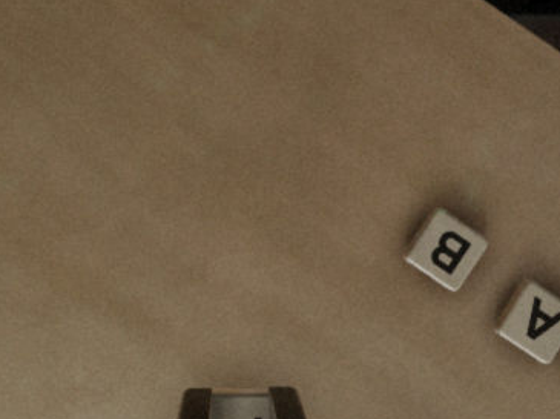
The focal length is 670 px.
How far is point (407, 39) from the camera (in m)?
0.206
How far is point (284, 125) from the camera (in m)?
0.205
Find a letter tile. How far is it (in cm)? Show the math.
Position in the image: (433, 250)
Edge pixels: (418, 231), (472, 267)
Size in the image = √((472 - 418)² + (267 - 231)²) = 65 px
True size ≈ 1.9 cm
Distance = focal length × true size / size in the image = 670 × 1.9 / 65 = 19.6 cm
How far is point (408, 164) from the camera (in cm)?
20.5
